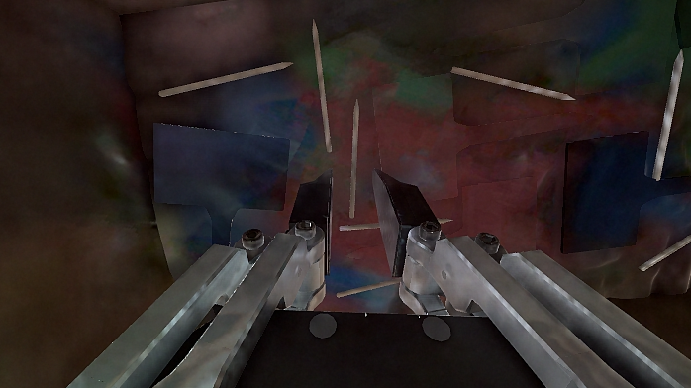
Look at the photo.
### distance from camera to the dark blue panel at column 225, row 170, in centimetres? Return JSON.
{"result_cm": 13}

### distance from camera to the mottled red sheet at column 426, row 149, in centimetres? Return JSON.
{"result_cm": 13}

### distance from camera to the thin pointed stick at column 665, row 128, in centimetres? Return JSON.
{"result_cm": 14}

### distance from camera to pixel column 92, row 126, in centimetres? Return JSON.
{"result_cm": 10}

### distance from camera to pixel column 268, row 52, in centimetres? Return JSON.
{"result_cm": 12}

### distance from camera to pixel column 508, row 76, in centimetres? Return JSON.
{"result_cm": 13}

